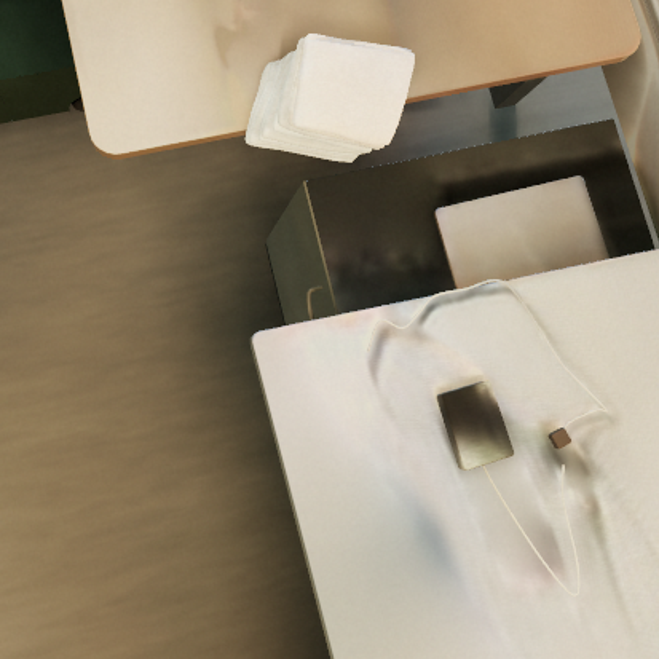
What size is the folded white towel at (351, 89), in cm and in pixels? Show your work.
True size ≈ 16.0 cm
Edge pixels: (298, 79), (404, 99)
Apparent size = √((404 - 298)² + (99 - 79)²) = 108 px
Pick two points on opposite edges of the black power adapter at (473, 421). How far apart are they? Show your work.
True size ≈ 11.4 cm
Edge pixels: (462, 386), (487, 464)
Apparent size = √((487 - 462)² + (464 - 386)²) = 82 px
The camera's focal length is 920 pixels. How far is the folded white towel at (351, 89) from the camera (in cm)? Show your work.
Distance from the camera = focal length · true size / apparent size = 920 · 16.0 / 108 = 136.3 cm
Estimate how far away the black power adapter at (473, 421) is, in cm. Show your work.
Distance from the camera = focal length · true size / apparent size = 920 · 11.4 / 82 = 127.9 cm
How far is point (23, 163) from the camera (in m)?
2.15
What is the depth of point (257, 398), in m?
2.08
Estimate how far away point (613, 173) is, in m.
1.64
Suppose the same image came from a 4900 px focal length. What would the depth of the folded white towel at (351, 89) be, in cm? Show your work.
Distance from the camera = focal length · true size / apparent size = 4900 · 16.0 / 108 = 725.9 cm
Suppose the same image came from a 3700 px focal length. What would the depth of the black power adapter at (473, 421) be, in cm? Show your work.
Distance from the camera = focal length · true size / apparent size = 3700 · 11.4 / 82 = 514.4 cm
